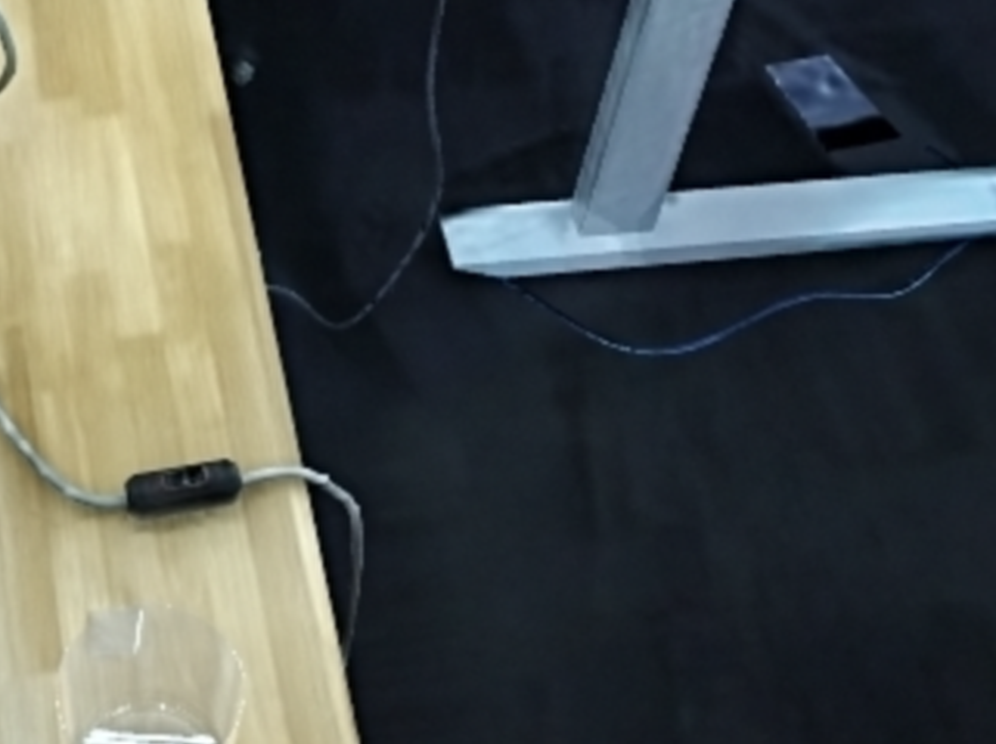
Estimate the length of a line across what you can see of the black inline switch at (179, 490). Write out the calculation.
Real span ≈ 6.3 cm
Edges: (127, 499), (241, 480)
Span in pixels = √((241 − 127)² + (499 − 480)²) = 116 px
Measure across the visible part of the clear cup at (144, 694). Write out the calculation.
Real span ≈ 9.0 cm
Edges: (55, 694), (245, 694)
Span in pixels = 245 − 55 = 190 px
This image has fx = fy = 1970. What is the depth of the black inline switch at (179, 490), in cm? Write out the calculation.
Distance = focal length × real span ÷ span in pixels = 1970 × 6.3 ÷ 116 = 107.0 cm
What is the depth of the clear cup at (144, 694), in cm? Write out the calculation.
Distance = focal length × real span ÷ span in pixels = 1970 × 9.0 ÷ 190 = 93.3 cm
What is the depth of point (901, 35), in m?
2.443
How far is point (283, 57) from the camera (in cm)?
236.2
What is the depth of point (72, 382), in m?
1.135
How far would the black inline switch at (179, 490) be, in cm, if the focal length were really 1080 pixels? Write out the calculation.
Distance = focal length × real span ÷ span in pixels = 1080 × 6.3 ÷ 116 = 58.7 cm
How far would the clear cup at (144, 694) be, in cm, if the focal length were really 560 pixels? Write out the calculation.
Distance = focal length × real span ÷ span in pixels = 560 × 9.0 ÷ 190 = 26.5 cm
